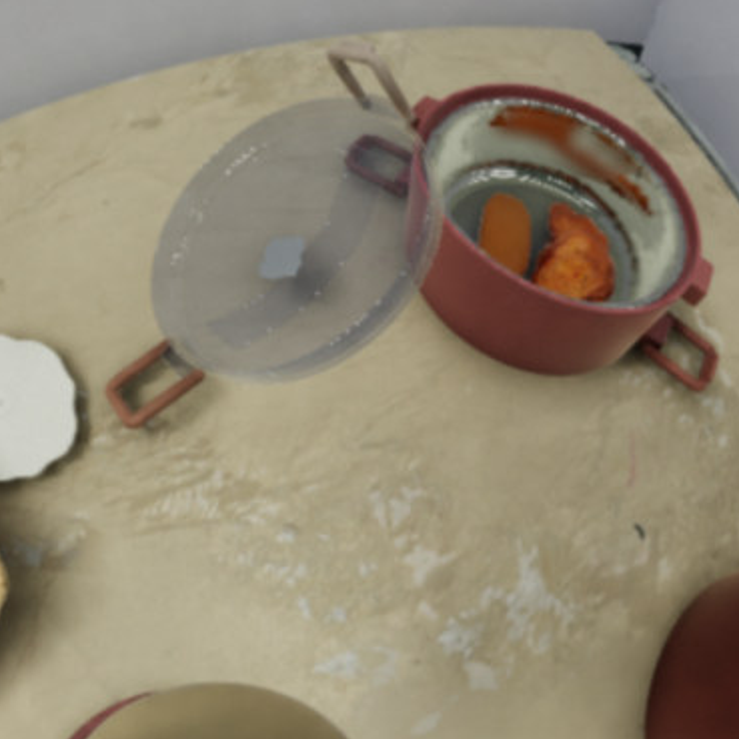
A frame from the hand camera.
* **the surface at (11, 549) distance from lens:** 20 cm
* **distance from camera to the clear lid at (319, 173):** 25 cm
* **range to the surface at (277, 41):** 37 cm
